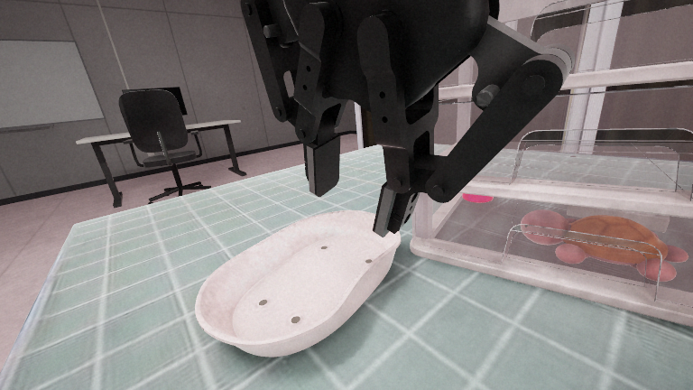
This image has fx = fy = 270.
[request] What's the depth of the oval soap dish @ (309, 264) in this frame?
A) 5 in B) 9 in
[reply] B) 9 in
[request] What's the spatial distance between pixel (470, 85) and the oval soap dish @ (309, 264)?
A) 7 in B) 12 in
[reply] A) 7 in
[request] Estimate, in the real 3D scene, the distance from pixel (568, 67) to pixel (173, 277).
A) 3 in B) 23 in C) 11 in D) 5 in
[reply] C) 11 in
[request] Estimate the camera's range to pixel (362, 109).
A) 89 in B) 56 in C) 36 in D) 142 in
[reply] C) 36 in
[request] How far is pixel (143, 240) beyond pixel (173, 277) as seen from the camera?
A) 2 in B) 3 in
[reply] B) 3 in
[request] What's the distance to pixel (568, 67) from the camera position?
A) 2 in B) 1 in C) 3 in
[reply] C) 3 in
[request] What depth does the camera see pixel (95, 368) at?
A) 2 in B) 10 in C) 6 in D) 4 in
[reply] C) 6 in
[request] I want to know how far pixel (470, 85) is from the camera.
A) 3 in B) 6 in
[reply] B) 6 in
